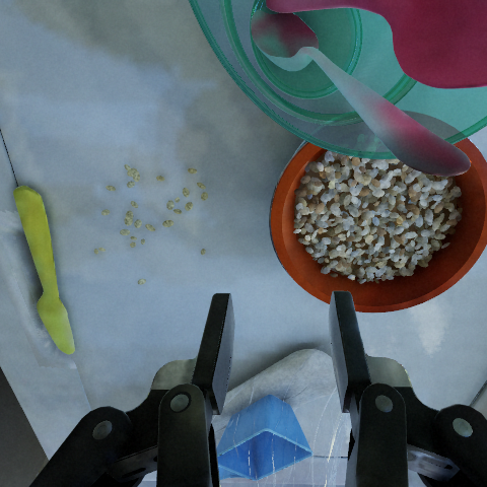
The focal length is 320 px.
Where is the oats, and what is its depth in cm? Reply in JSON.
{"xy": [368, 202], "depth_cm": 17.7}
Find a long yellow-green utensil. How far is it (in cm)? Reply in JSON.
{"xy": [56, 322], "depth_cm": 29.1}
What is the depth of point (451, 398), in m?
0.368
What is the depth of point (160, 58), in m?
0.188
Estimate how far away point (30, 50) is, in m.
0.187
